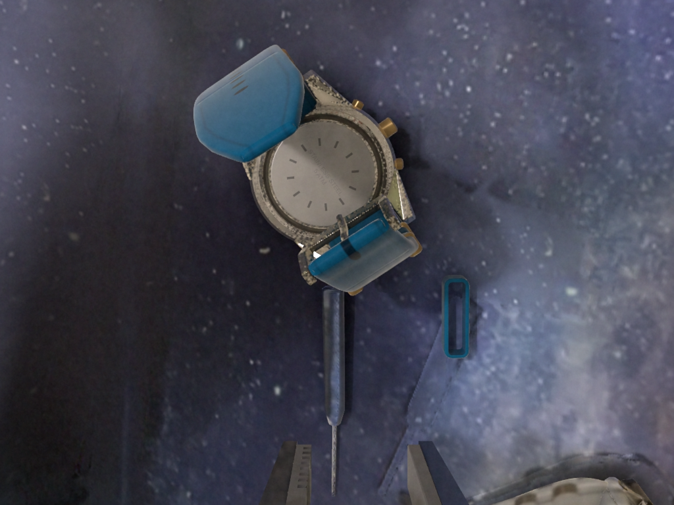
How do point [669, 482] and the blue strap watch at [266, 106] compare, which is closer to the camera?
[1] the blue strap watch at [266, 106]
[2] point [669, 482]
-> 1
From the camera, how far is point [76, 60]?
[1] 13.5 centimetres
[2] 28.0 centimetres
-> 2
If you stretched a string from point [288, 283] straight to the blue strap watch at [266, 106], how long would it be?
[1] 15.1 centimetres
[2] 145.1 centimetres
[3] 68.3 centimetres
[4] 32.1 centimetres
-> 1
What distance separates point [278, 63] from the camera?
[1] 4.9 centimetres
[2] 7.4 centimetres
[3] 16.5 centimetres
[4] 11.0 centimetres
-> 3
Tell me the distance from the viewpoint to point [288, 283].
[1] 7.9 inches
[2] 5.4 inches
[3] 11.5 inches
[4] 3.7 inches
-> 3
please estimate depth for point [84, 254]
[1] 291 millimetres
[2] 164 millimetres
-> 1
